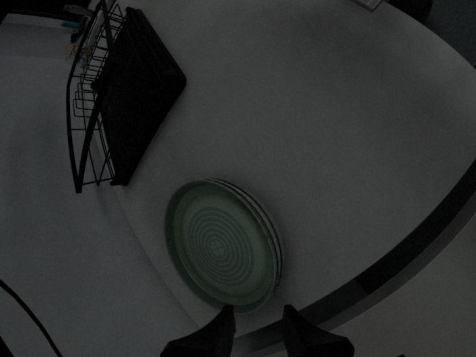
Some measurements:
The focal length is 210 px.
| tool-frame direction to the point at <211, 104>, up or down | up |
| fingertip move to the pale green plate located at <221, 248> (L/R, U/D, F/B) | left by 4 centimetres, then up by 2 centimetres, then forward by 12 centimetres |
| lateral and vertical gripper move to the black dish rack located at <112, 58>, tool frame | left by 18 centimetres, then up by 25 centimetres |
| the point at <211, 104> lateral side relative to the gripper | left |
